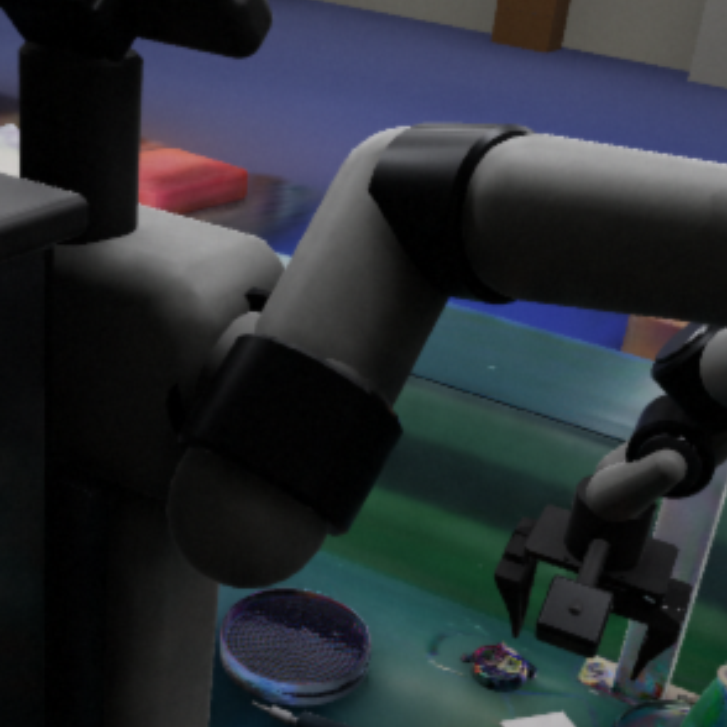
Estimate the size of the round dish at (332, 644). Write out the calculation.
Actual size ~ 12.9 cm
Opposite edges: (220, 646), (370, 646)
Size in pixels = 370 - 220 = 150 px
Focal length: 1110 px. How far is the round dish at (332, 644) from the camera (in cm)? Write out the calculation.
Depth = focal length * actual size / size in pixels = 1110 * 12.9 / 150 = 95.5 cm
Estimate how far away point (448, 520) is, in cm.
120.4
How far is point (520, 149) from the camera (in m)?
0.508
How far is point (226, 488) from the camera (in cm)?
50.2
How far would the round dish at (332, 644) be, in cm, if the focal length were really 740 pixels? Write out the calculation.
Depth = focal length * actual size / size in pixels = 740 * 12.9 / 150 = 63.6 cm
